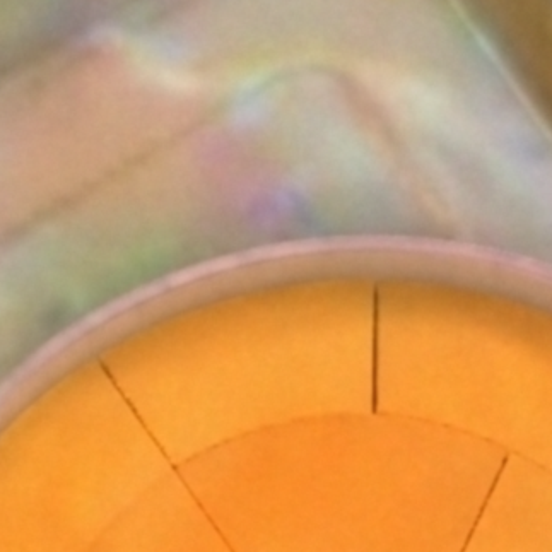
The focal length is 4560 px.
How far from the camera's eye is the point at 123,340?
519 mm

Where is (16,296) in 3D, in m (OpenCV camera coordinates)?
(-0.033, 0.003, 0.572)

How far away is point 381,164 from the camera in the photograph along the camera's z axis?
1.903ft

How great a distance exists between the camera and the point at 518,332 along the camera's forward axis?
0.521 metres

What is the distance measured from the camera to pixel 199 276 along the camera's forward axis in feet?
1.688

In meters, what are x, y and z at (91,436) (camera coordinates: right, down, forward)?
(-0.021, 0.018, 0.515)

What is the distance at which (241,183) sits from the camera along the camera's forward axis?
57.9cm

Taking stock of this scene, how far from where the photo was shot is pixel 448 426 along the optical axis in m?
0.519

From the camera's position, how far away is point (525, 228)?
1.896ft

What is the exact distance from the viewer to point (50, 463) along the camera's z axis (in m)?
0.513

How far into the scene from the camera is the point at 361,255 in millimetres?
517

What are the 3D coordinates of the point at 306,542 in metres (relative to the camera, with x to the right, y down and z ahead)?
(0.003, 0.030, 0.514)
